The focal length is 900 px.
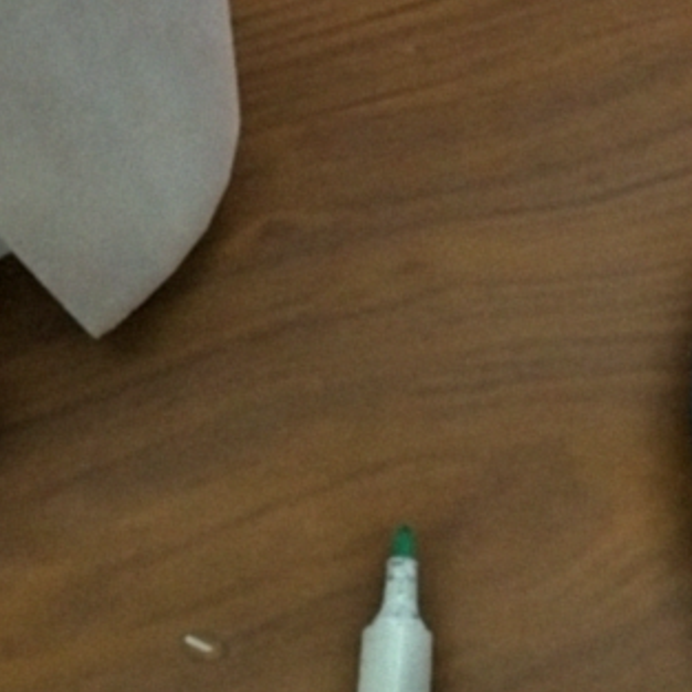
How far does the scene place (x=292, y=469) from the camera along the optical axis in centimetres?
18.4

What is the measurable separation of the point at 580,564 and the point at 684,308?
6.5 cm

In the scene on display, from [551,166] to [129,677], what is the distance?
0.493 ft

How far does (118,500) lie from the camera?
18.3 cm

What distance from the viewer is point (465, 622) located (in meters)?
0.16

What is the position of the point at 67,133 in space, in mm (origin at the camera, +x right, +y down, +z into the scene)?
(-42, -31, 143)

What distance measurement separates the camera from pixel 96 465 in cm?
18.8

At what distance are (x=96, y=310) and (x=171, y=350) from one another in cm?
2.8

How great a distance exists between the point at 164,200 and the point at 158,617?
0.260ft

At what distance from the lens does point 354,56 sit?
0.25 meters

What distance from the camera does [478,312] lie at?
20.2 cm

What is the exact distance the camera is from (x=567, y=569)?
0.17 metres

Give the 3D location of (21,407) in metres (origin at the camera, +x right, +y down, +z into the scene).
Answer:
(-0.070, 0.014, 0.197)

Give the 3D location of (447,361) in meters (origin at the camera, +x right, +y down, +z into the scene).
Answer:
(0.022, 0.004, 0.196)

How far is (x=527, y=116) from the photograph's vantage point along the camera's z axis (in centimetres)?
23.2

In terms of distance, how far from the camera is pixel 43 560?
177 mm

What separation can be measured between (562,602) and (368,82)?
14.2 cm

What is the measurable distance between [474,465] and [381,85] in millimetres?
108
